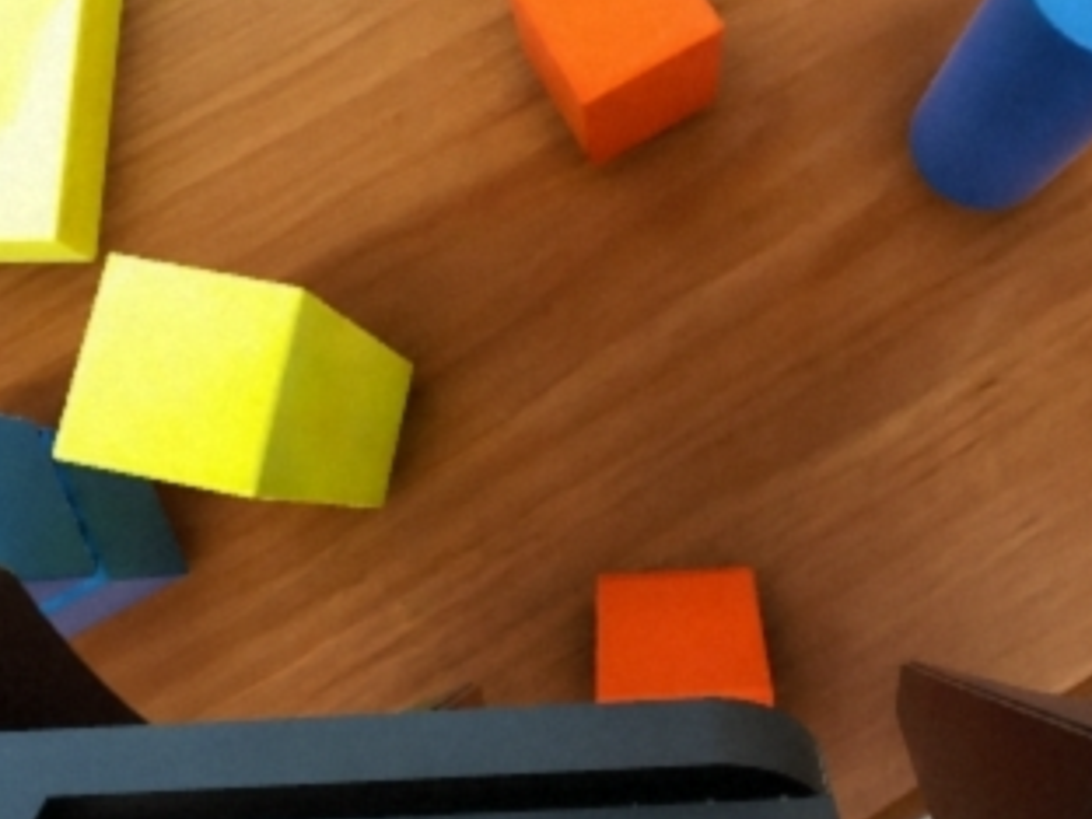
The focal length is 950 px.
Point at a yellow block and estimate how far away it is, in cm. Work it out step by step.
Location: (169, 397)
Edge pixels: (217, 489), (258, 280)
Size in pixels = sqrt((258 - 217)**2 + (489 - 280)**2) = 213 px
True size ~ 2.8 cm
Distance = focal length * true size / size in pixels = 950 * 2.8 / 213 = 12.5 cm
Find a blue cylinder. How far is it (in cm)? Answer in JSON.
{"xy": [1020, 106], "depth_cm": 14.9}
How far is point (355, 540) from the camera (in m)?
0.181
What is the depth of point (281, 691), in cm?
17.7
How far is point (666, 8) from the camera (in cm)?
16.8
